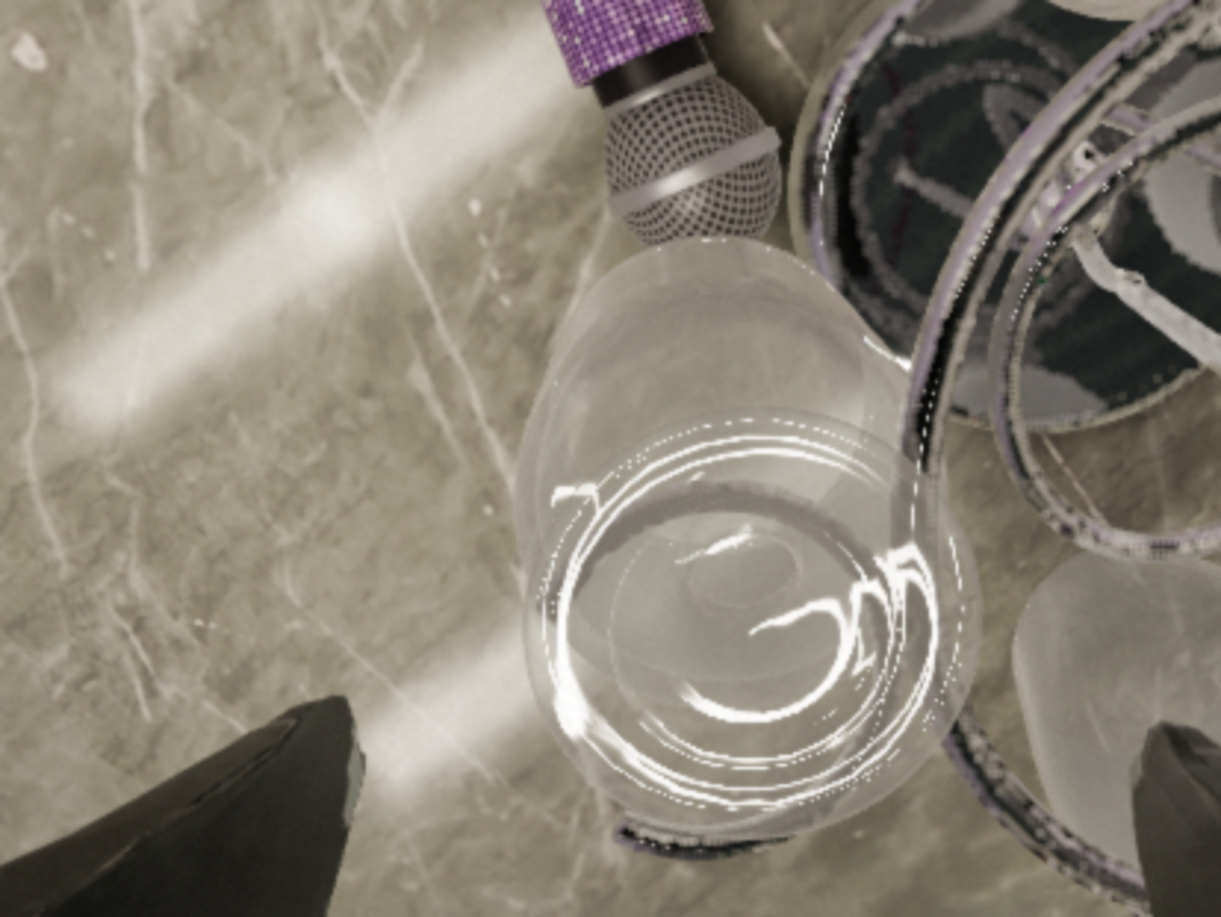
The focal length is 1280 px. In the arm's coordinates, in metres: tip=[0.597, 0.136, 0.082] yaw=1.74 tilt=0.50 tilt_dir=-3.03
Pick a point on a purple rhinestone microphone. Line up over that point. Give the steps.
Purple rhinestone microphone: pixel (626, 51)
Where the gripper would land: (735, 601)
Gap right in the picture: about -0.025 m
Gap up in the picture: about 0.065 m
Picture right, in the arm's axes = (cos(yaw), sin(yaw)) = (cos(1.74), sin(1.74)) = (-0.168, 0.986)
Picture up, in the arm's axes = (-sin(yaw), cos(yaw)) = (-0.986, -0.168)
Move = gap right * picture right + gap up * picture up = -0.025 * (-0.168, 0.986) + 0.065 * (-0.986, -0.168) = (-0.060, -0.036) m
New position = tip + move = (0.597, 0.136) + (-0.060, -0.036) = (0.537, 0.100) m
Length of the move = sqrt((-0.060)^2 + (-0.036)^2) = 0.070 m
Lined up before moving (within 0.02 m)? 0.070 >= 0.02, so no
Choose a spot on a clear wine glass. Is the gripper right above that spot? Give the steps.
Clear wine glass: pixel (774, 623)
Where the gripper would land: (735, 601)
Gap right in the picture: about 0.005 m
Gap up in the picture: about -0.004 m
Picture right, in the arm's axes = (cos(yaw), sin(yaw)) = (cos(1.74), sin(1.74)) = (-0.168, 0.986)
Picture up, in the arm's axes = (-sin(yaw), cos(yaw)) = (-0.986, -0.168)
Move = gap right * picture right + gap up * picture up = 0.005 * (-0.168, 0.986) + (-0.004) * (-0.986, -0.168) = (0.003, 0.006) m
New position = tip + move = (0.597, 0.136) + (0.003, 0.006) = (0.600, 0.142) m
Length of the move = sqrt(0.003^2 + 0.006^2) = 0.007 m
Lined up (within 0.02 m)? 0.007 < 0.02, so yes
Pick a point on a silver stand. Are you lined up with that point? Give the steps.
Silver stand: pixel (1004, 196)
Where the gripper would land: (735, 601)
Gap right in the picture: about 0.031 m
Gap up in the picture: about 0.047 m
Picture right, in the arm's axes = (cos(yaw), sin(yaw)) = (cos(1.74), sin(1.74)) = (-0.168, 0.986)
Picture up, in the arm's axes = (-sin(yaw), cos(yaw)) = (-0.986, -0.168)
Move = gap right * picture right + gap up * picture up = 0.031 * (-0.168, 0.986) + 0.047 * (-0.986, -0.168) = (-0.052, 0.023) m
New position = tip + move = (0.597, 0.136) + (-0.052, 0.023) = (0.545, 0.159) m
Length of the move = sqrt((-0.052)^2 + 0.023^2) = 0.057 m
Lined up (within 0.02 m)? 0.057 >= 0.02, so no
